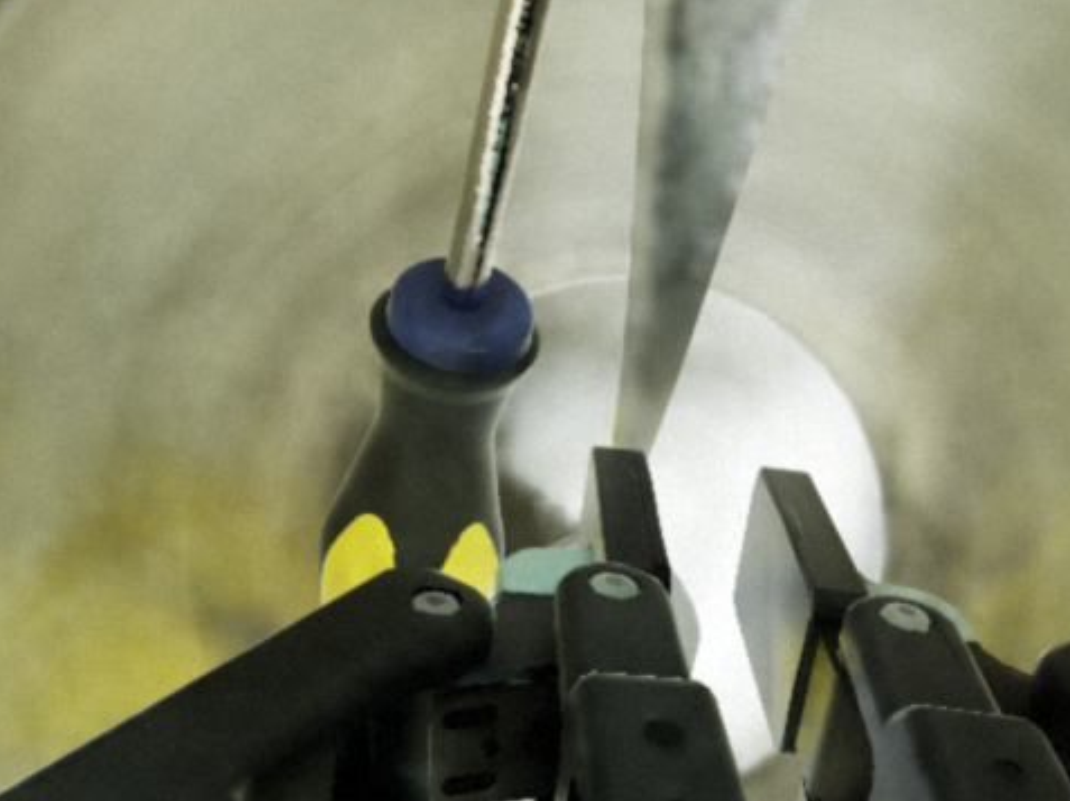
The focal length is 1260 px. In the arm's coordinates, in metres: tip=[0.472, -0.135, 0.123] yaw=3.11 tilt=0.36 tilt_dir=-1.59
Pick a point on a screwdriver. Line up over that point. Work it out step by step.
Screwdriver: pixel (445, 308)
Going straight down, the gripper lands at: (629, 479)
Gap right in the picture ≈ -0.036 m
Gap up in the picture ≈ 0.025 m
Picture right, in the arm's axes = (cos(yaw), sin(yaw)) = (cos(3.11), sin(3.11)) = (-1.000, 0.032)
Picture up, in the arm's axes = (-sin(yaw), cos(yaw)) = (-0.032, -1.000)
Move = gap right × picture right + gap up × picture up = -0.036 × (-1.000, 0.032) + 0.025 × (-0.032, -1.000) = (0.035, -0.026) m
New position = tip + move = (0.472, -0.135) + (0.035, -0.026) = (0.507, -0.161) m
Length of the move = √(0.035² + (-0.026)²) = 0.044 m
Lined up before moving (within 0.02 m)? 0.044 ≥ 0.02, so no
